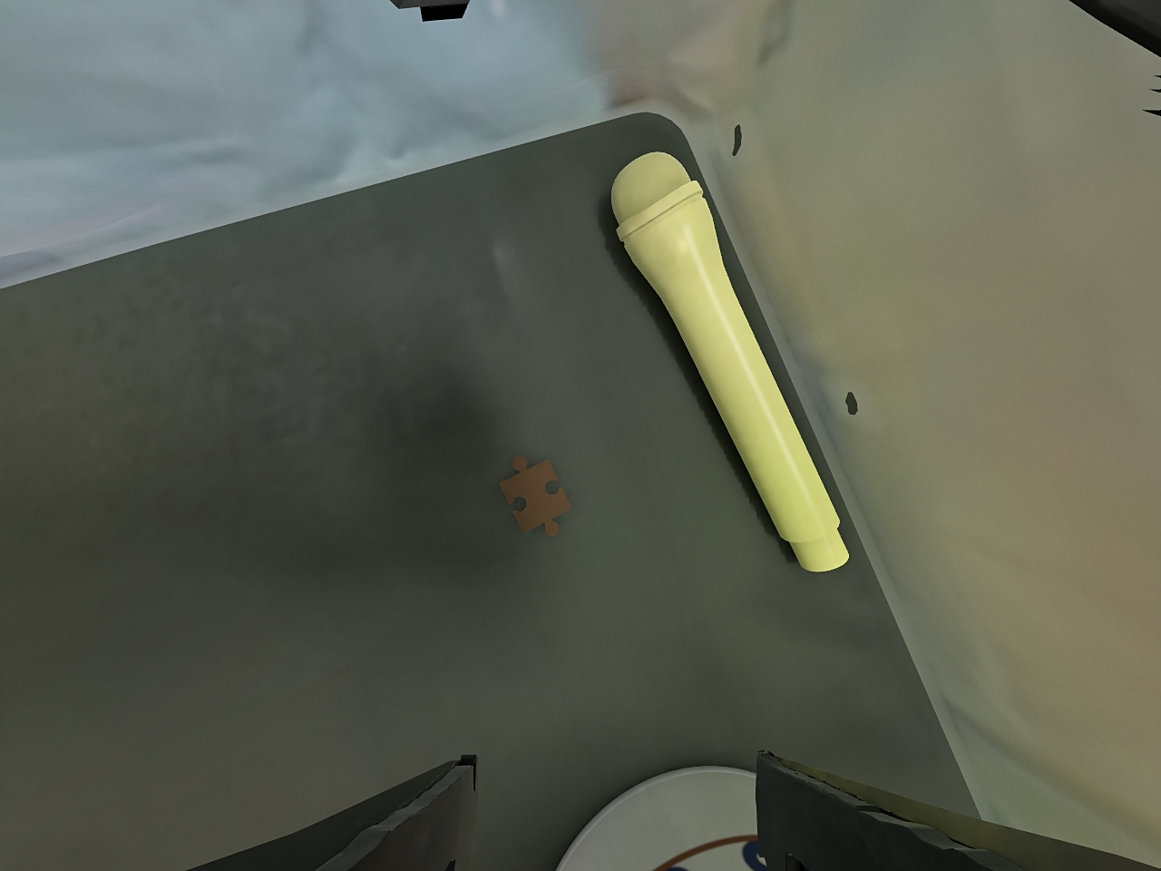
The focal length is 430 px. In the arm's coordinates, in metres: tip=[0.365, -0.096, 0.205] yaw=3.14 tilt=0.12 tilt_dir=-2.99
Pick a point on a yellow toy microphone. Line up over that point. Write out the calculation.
Yellow toy microphone: pixel (775, 448)
Spot straight below the gripper: (556, 577)
Offset right in the image ~ 0.113 m
Offset up in the image ~ 0.069 m
Image right, in the arm's axes = (cos(yaw), sin(yaw)) = (cos(3.14), sin(3.14)) = (-1.000, 0.002)
Image up, in the arm's axes = (-sin(yaw), cos(yaw)) = (-0.002, -1.000)
Move = offset right * image right + offset up * image up = 0.113 * (-1.000, 0.002) + 0.069 * (-0.002, -1.000) = (-0.113, -0.069) m
Target = tip + move = (0.365, -0.096) + (-0.113, -0.069) = (0.252, -0.165) m
Length of the move = sqrt((-0.113)**2 + (-0.069)**2) = 0.132 m
Lined up already (within 0.02 m)? 0.132 >= 0.02, so no
